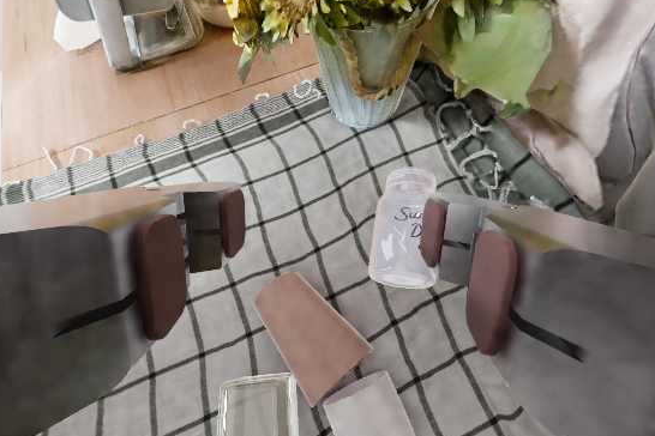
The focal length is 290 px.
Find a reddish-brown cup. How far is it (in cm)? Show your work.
Location: (324, 339)
Endpoints: (257, 293), (342, 378)
Size in pixels = √((342 - 257)² + (378 - 293)²) = 120 px
Actual size ≈ 11.2 cm
Distance from the camera = focal length × actual size / size in pixels = 290 × 11.2 / 120 = 27.1 cm
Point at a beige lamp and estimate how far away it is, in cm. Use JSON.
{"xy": [209, 14], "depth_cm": 50.5}
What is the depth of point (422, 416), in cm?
28.8
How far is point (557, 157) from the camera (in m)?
0.328
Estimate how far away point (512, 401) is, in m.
0.289
